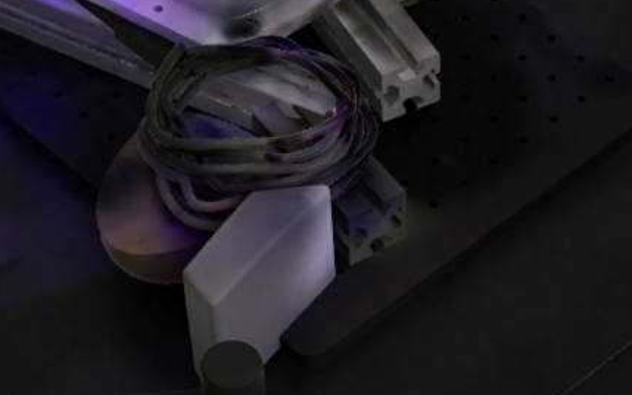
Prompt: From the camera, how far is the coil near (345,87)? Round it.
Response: I'd estimate 1.7 m.

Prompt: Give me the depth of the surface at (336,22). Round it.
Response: Roughly 1.8 m from the viewpoint.

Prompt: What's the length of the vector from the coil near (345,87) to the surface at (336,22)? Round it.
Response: About 0.1 m, straight-line.

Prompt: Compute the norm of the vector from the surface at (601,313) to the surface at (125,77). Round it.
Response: Around 0.3 m.

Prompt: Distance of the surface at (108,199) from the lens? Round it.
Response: I'd estimate 1.6 m.

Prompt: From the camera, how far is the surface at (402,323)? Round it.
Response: Its depth is about 1.7 m.

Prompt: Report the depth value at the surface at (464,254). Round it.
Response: 1.7 m from the camera.

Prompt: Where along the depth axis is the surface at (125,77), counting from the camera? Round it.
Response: Depth: 1.8 m.

